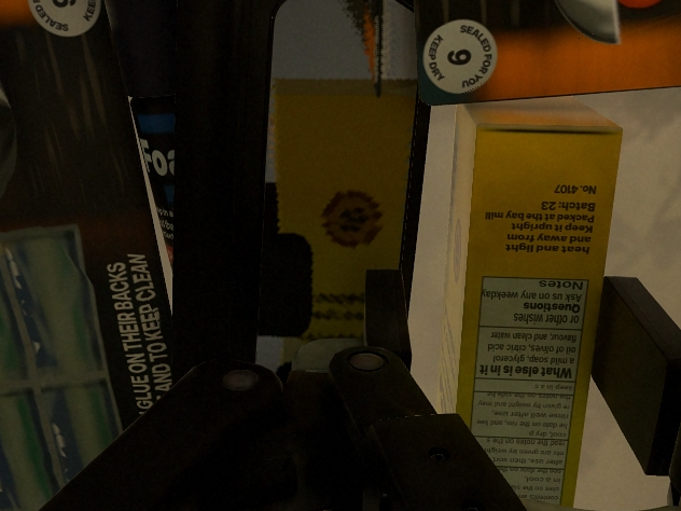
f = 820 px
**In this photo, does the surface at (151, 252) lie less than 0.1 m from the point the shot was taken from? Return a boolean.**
false

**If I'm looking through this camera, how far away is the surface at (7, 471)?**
0.201 m

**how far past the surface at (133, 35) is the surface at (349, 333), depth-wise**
0.024 m

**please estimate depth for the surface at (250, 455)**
0.112 m

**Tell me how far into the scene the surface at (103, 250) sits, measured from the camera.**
0.184 m

